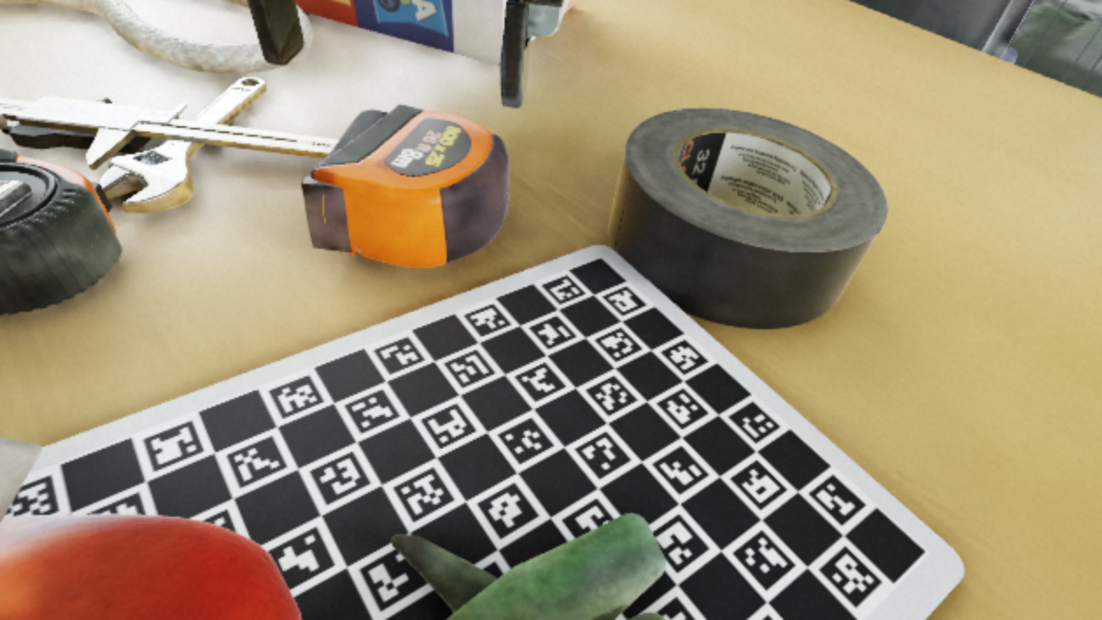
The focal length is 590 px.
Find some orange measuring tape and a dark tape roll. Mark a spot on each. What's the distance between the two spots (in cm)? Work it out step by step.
Orange measuring tape: pixel (409, 211), depth ≈ 24.2 cm
Dark tape roll: pixel (757, 195), depth ≈ 33.0 cm
Difference in the image plane ≈ 17.3 cm
Depth difference = 33.0 - 24.2 = 8.8 cm
Straight-line distance = √(difference in the image plane² + depth difference²) = √(17.3² + 8.8²) = 19.4 cm
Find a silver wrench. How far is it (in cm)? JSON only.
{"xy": [134, 172], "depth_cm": 28.6}
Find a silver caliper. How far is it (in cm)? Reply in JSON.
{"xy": [116, 126], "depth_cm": 30.5}
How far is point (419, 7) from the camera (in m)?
0.426
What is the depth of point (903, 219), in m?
0.357
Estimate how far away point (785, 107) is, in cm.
44.7
